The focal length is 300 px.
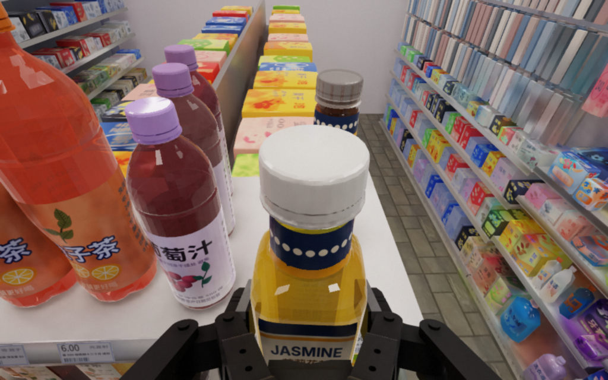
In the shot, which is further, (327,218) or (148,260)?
(148,260)

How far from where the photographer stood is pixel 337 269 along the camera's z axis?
0.129 meters

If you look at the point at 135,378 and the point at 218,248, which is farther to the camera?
the point at 218,248

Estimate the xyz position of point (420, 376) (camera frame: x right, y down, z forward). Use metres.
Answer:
(0.051, 0.082, 0.129)

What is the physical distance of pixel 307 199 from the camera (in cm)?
9.7

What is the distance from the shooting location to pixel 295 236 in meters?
0.113

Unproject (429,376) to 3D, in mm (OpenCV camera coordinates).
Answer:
(54, 80, 126)

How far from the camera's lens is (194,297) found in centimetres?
27.8

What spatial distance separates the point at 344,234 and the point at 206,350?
78 mm

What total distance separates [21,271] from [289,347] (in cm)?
28.0

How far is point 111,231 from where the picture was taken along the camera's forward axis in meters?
0.259

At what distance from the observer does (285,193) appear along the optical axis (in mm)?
99

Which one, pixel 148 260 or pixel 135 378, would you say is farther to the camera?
pixel 148 260

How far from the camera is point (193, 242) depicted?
0.236m

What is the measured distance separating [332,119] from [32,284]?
320mm

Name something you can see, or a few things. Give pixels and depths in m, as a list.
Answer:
- yellow tea bottle [294, 265]: 0.124 m
- grape drink bottle [188, 249]: 0.238 m

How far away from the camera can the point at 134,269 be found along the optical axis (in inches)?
11.52

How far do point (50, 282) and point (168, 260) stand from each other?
147 mm
